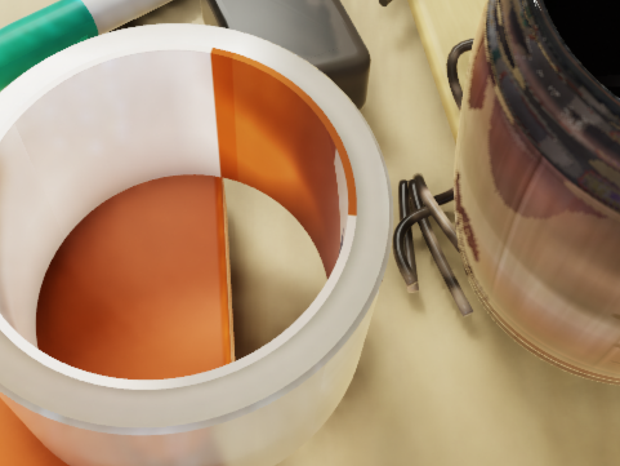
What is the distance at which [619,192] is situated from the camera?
123 mm

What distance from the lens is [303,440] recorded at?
0.174 metres

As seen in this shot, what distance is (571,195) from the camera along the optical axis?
13.1cm

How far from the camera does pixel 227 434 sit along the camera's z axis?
0.452 feet

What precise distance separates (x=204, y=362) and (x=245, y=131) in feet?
0.189

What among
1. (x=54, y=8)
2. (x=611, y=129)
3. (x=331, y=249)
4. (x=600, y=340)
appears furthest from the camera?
(x=54, y=8)

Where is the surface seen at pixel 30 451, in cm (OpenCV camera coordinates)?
(-6.4, 5.0, 17.4)

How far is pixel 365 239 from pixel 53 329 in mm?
87

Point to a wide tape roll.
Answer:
(245, 131)

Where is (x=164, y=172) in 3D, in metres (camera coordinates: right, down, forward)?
(-0.040, -0.017, 0.211)

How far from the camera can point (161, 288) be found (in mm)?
196

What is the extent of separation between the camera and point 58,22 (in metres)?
0.255

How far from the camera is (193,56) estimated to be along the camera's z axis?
17.2 centimetres

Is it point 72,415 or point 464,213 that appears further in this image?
point 464,213

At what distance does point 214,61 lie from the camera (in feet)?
0.567

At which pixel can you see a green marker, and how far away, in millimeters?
(137, 1), 268 millimeters

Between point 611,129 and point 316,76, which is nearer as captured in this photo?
point 611,129

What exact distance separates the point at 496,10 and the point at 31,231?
0.115m

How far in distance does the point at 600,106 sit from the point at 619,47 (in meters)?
0.111
